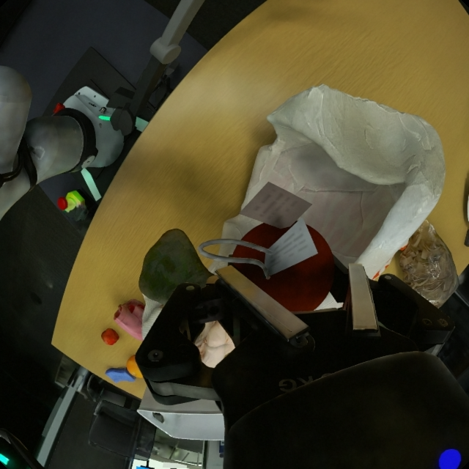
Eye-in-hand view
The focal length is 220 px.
Along the gripper's pointing direction, how far is the fingertip plane from the pink cloth near 135,308?
A) 46.2 centimeters B) 23.0 centimeters C) 11.5 centimeters
=> B) 23.0 centimeters
What lateral correction lines the TCP up with the pink cloth near 135,308?
A) left 26.5 centimeters B) right 26.5 centimeters
=> A) left 26.5 centimeters
